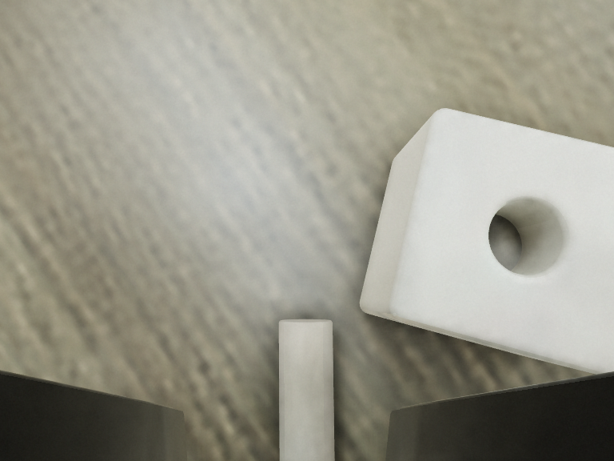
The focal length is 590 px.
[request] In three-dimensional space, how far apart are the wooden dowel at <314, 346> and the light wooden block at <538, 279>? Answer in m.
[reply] 0.035
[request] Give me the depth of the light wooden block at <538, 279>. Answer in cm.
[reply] 7.6
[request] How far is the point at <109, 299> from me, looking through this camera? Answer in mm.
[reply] 101
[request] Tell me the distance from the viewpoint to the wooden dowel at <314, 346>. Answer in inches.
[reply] 3.7
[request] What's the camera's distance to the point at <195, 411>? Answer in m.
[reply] 0.100
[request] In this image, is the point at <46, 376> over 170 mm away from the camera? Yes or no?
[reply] no
